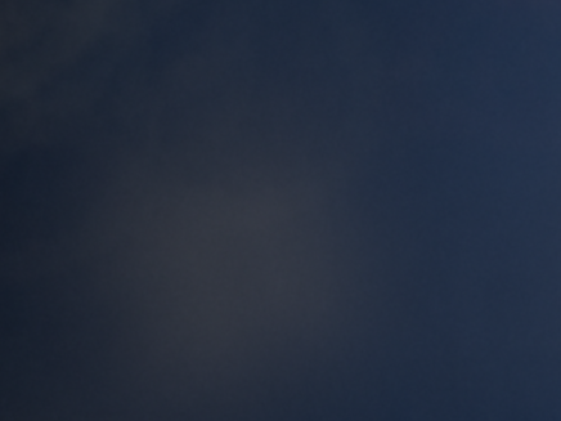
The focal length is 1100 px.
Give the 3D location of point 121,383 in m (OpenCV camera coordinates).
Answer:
(-0.004, 0.005, 0.029)

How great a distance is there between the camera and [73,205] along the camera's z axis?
0.100 feet

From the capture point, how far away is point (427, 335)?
1.09 inches

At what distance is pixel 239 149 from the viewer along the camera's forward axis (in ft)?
0.097

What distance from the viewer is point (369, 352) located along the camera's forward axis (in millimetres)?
28

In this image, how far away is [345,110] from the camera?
2.9 centimetres

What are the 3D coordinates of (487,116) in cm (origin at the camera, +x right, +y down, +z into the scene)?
(0.5, -0.2, 2.9)

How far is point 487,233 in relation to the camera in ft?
0.092

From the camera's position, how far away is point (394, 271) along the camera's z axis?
0.028m

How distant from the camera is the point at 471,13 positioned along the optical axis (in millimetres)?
30

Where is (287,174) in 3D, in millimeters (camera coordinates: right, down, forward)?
(0, -1, 29)

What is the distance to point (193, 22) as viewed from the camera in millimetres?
31
